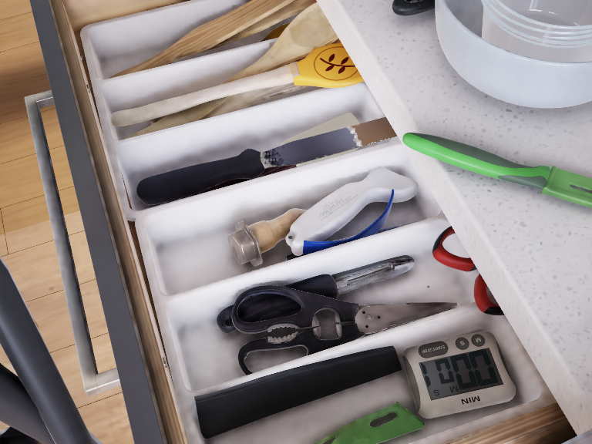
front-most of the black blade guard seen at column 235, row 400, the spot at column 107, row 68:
the black blade guard seen at column 235, row 400
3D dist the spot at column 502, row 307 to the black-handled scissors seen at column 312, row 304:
0.178 m
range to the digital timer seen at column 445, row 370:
0.600 m
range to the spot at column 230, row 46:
0.856 m
